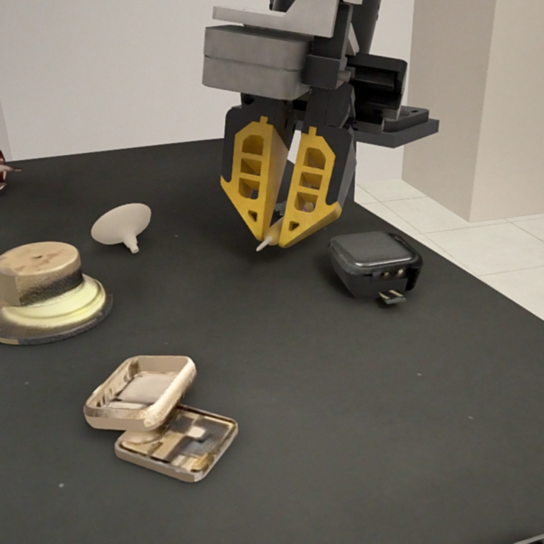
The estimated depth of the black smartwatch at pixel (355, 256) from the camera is 324 mm.
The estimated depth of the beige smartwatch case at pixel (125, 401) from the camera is 245 mm.
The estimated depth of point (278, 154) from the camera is 349 mm.
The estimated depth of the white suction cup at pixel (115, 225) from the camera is 378 mm.
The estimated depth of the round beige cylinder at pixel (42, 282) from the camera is 295 mm.
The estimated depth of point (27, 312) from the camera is 297 mm.
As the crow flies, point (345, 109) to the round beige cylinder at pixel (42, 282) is 166 mm.
